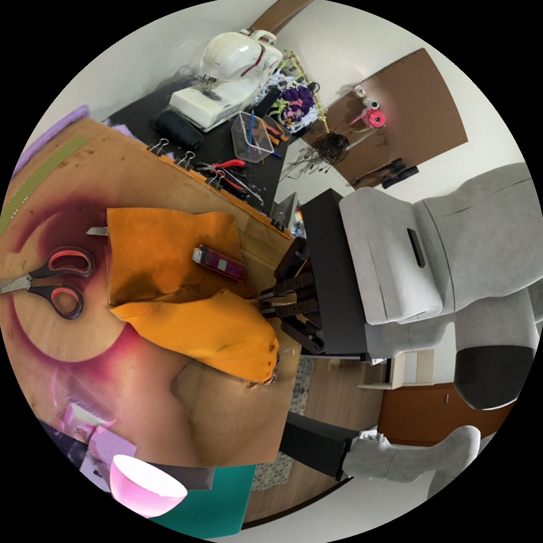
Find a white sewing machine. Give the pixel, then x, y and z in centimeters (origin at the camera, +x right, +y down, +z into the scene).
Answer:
(248, 72), at (-6.0, -52.0, 30.1)

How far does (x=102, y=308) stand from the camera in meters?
0.160

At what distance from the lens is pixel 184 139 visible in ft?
0.952

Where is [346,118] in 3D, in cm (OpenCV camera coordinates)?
(41.9, -85.8, 76.6)

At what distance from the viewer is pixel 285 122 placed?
722 millimetres

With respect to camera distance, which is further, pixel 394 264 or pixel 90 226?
pixel 90 226

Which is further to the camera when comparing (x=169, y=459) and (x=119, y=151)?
(x=119, y=151)

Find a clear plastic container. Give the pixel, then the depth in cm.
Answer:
[247, 149], 36.2 cm

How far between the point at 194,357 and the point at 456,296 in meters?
0.264

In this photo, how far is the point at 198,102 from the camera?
26.5 cm

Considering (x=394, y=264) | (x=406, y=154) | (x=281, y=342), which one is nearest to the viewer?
(x=394, y=264)

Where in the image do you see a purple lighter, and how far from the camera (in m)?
(201, 256), 0.244 m

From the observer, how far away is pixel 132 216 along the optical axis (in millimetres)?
188

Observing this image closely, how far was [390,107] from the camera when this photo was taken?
2.018 ft

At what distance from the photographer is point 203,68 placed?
0.207 m

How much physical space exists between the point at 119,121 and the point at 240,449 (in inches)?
25.68

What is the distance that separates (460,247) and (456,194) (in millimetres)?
41

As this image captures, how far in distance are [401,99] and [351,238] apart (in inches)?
47.51

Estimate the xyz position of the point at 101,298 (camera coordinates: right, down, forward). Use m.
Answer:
(-0.203, 0.032, 0.162)

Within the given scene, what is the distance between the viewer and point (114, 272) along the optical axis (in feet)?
0.567
